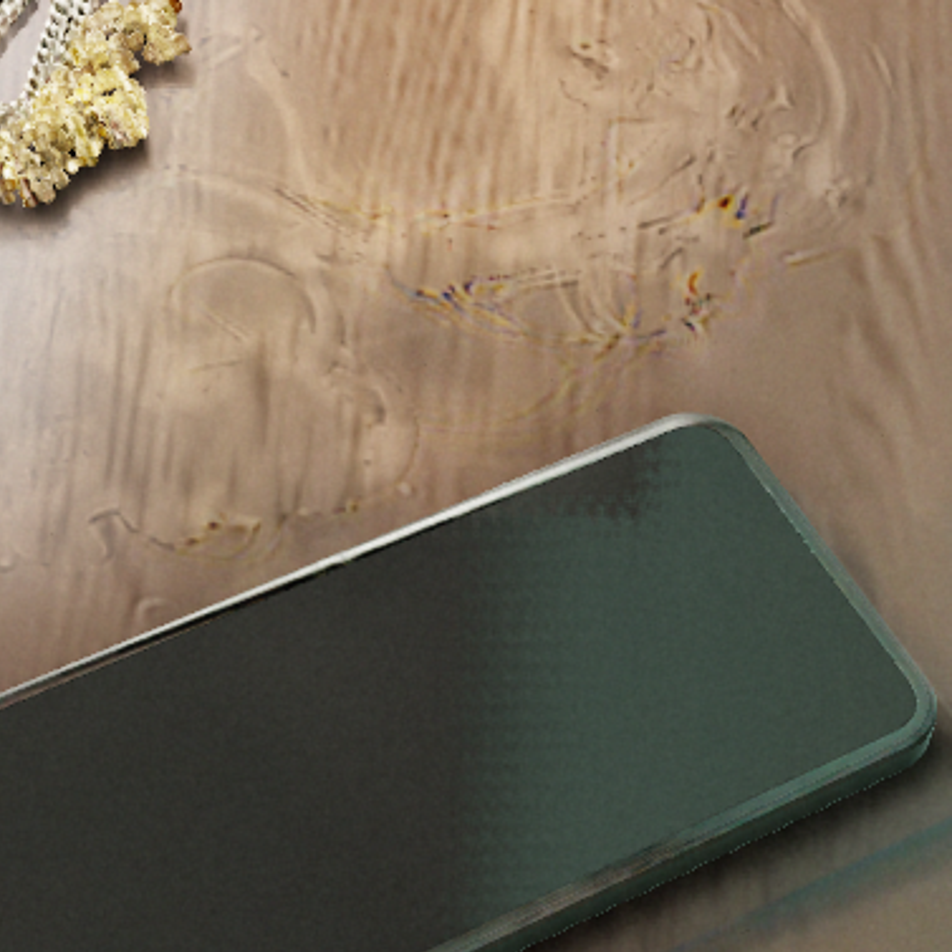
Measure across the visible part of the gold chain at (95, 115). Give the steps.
True size ≈ 2.0 cm
Edges: (50, 78), (133, 146)
Apparent size = √((133 - 50)² + (146 - 78)²) = 107 px
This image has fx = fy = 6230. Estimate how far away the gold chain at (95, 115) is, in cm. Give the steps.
Distance from the camera = focal length · true size / apparent size = 6230 · 2.0 / 107 = 116.4 cm
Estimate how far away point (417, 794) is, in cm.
101.4
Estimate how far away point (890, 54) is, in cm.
112.5
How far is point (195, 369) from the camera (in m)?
1.076
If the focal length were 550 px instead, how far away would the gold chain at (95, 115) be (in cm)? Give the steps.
Distance from the camera = focal length · true size / apparent size = 550 · 2.0 / 107 = 10.3 cm
